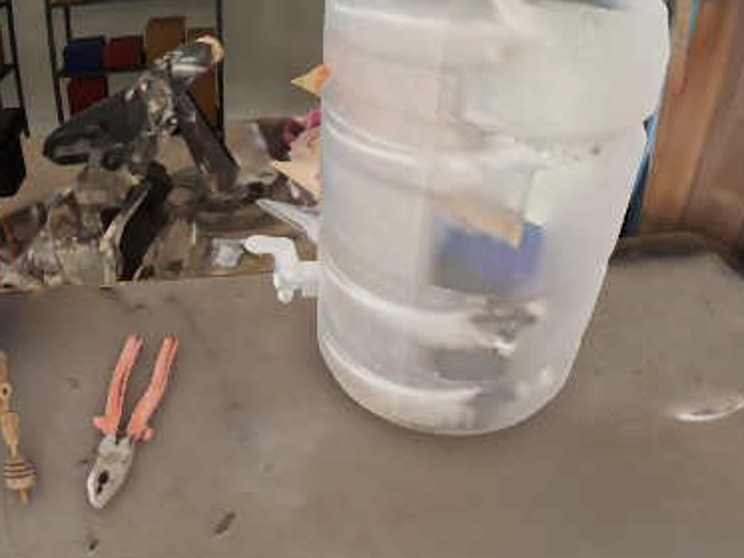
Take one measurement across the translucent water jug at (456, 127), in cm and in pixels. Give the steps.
Physical size: about 24.3 cm
Opposite edges: (324, 83), (633, 186)
Size in the image = sqrt((633 - 324)^2 + (186 - 83)^2) = 326 px
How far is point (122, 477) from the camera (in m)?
0.428
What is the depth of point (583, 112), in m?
0.341
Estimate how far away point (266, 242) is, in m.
0.523
